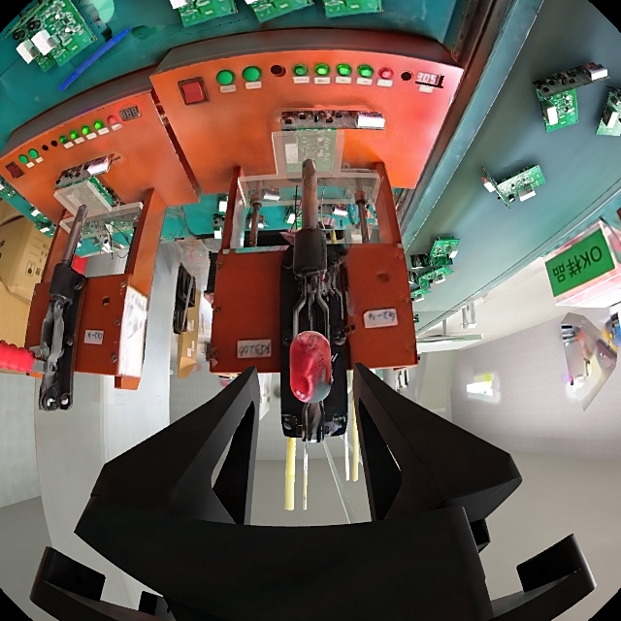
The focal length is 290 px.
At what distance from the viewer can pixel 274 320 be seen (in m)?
0.253

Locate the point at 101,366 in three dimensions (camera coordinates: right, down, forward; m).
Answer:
(-0.232, 0.062, 0.256)

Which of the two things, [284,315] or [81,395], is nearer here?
[284,315]

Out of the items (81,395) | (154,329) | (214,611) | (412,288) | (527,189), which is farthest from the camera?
(154,329)

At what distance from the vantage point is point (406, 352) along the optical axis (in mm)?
244

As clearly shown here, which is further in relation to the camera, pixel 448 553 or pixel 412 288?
pixel 412 288

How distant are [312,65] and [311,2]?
8.1 centimetres

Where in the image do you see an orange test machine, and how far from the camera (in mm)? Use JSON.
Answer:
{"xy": [210, 103], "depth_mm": 224}

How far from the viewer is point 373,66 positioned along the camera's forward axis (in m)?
0.192

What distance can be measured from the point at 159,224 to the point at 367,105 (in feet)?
1.026

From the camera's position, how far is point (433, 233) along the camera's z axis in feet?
1.773

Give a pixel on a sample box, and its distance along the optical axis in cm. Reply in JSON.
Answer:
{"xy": [575, 267], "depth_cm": 53.9}

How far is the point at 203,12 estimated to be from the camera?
0.514 ft

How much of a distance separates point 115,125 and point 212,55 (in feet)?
0.444

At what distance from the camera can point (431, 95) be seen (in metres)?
0.217

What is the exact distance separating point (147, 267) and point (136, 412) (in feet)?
4.773

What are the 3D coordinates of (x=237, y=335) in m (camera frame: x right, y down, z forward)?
(-0.065, 0.022, 0.250)

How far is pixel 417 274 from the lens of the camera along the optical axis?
0.737 metres

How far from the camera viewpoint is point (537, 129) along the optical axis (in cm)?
24.9

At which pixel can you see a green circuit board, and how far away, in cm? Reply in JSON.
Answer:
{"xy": [315, 117], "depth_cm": 23.2}
